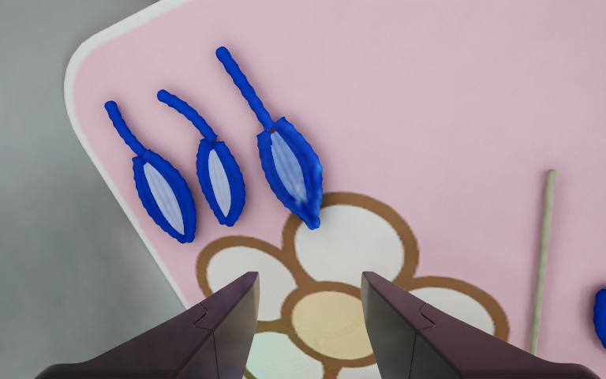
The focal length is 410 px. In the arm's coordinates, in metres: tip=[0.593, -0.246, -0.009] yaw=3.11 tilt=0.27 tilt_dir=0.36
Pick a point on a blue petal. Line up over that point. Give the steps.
Blue petal: pixel (291, 173)
Spot straight below the gripper: (339, 194)
Error right in the image: about -0.023 m
Error up in the image: about 0.011 m
Image right, in the arm's axes = (cos(yaw), sin(yaw)) = (cos(3.11), sin(3.11)) = (-1.000, 0.032)
Image up, in the arm's axes = (-sin(yaw), cos(yaw)) = (-0.032, -1.000)
Move = error right * image right + error up * image up = -0.023 * (-1.000, 0.032) + 0.011 * (-0.032, -1.000) = (0.023, -0.012) m
Goal = tip + move = (0.593, -0.246) + (0.023, -0.012) = (0.616, -0.258) m
Length of the move = sqrt(0.023^2 + (-0.012)^2) = 0.026 m
Lined up before moving (within 0.02 m)? 0.026 >= 0.02, so no
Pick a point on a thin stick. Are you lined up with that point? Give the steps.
Thin stick: pixel (549, 202)
Spot straight below the gripper: (339, 194)
Error right in the image: about 0.091 m
Error up in the image: about 0.011 m
Image right, in the arm's axes = (cos(yaw), sin(yaw)) = (cos(3.11), sin(3.11)) = (-1.000, 0.032)
Image up, in the arm's axes = (-sin(yaw), cos(yaw)) = (-0.032, -1.000)
Move = error right * image right + error up * image up = 0.091 * (-1.000, 0.032) + 0.011 * (-0.032, -1.000) = (-0.091, -0.008) m
Goal = tip + move = (0.593, -0.246) + (-0.091, -0.008) = (0.502, -0.254) m
Length of the move = sqrt((-0.091)^2 + (-0.008)^2) = 0.091 m
Lined up (within 0.02 m)? 0.091 >= 0.02, so no
